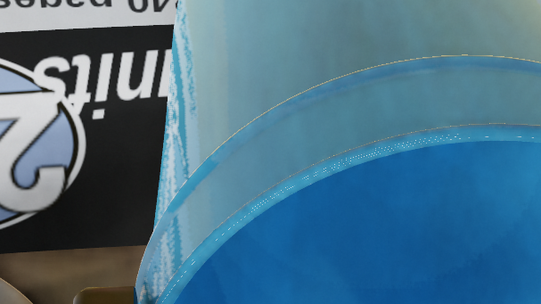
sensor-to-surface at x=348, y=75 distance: 14.9 cm
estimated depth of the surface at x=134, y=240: 29.3 cm
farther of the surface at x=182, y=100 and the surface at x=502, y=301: The surface at x=502, y=301
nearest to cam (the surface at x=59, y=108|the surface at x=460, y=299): The surface at x=460, y=299
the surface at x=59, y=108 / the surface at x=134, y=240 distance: 3.5 cm
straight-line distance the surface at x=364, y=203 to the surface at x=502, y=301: 3.8 cm
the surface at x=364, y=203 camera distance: 24.3 cm
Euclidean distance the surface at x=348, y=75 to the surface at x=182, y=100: 4.0 cm
